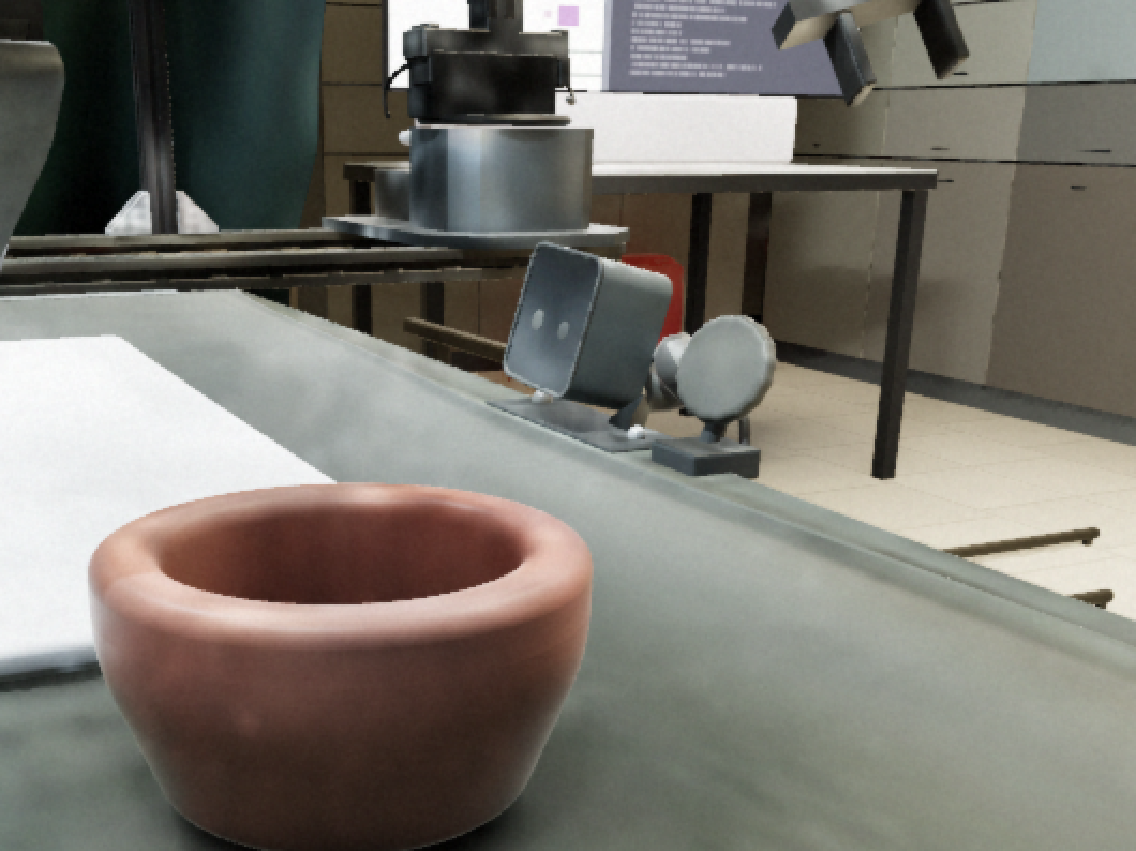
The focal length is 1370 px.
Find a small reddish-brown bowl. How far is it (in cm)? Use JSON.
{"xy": [406, 635], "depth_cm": 15.9}
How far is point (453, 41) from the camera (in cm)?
86.1
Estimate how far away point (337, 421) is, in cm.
44.8
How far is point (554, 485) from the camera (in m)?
0.370
